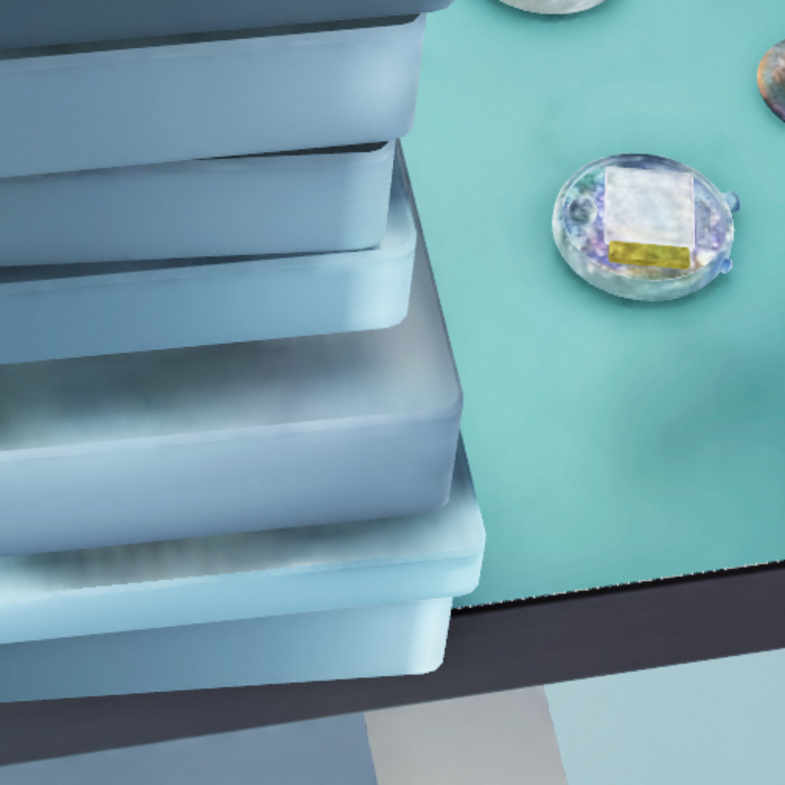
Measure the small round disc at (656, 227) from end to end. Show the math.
Physical size ≈ 4.5 cm
Edge pixels: (553, 214), (733, 238)
Size in pixels = √((733 - 553)² + (238 - 214)²) = 182 px
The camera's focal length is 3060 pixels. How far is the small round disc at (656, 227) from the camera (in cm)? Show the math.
Depth = focal length × physical size / size in pixels = 3060 × 4.5 / 182 = 75.7 cm
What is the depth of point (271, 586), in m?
0.647
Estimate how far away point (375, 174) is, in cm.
52.4
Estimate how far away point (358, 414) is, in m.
0.625
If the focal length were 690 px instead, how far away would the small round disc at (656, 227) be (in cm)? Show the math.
Depth = focal length × physical size / size in pixels = 690 × 4.5 / 182 = 17.1 cm
